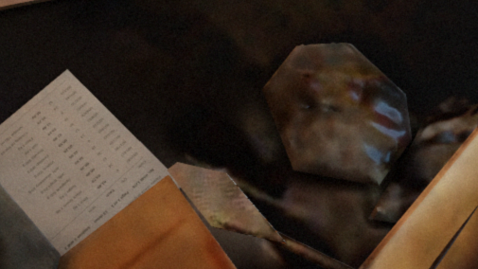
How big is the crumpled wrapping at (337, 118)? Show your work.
Physical size ≈ 12.1 cm
Edge pixels: (276, 70), (394, 163)
Size in the image = √((394 − 276)² + (163 − 70)²) = 150 px
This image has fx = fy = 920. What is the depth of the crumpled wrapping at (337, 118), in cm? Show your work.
Depth = focal length × physical size / size in the image = 920 × 12.1 / 150 = 74.2 cm
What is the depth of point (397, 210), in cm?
68.0
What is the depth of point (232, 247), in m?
0.695
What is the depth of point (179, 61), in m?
0.790
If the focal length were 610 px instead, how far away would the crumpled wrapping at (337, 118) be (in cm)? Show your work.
Depth = focal length × physical size / size in the image = 610 × 12.1 / 150 = 49.2 cm
